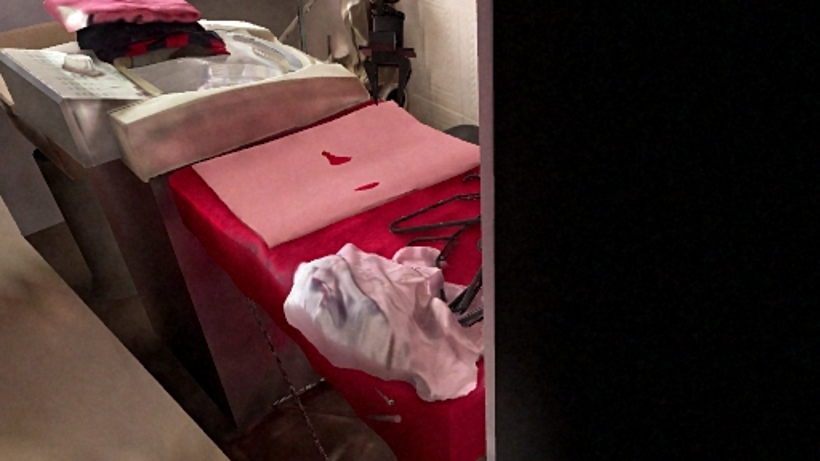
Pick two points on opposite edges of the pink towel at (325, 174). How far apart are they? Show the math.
Actual span ≈ 48.8 cm
Edges: (227, 207), (445, 134)
Span in pixels = √((445 - 227)² + (207 - 134)²) = 230 px
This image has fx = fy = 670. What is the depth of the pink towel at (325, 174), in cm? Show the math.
Distance = focal length · actual span / span in pixels = 670 · 48.8 / 230 = 142.2 cm
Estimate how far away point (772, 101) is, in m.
0.347
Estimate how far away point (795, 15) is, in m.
0.319
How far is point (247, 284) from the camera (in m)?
1.281
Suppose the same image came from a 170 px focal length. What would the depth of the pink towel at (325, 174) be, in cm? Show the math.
Distance = focal length · actual span / span in pixels = 170 · 48.8 / 230 = 36.1 cm
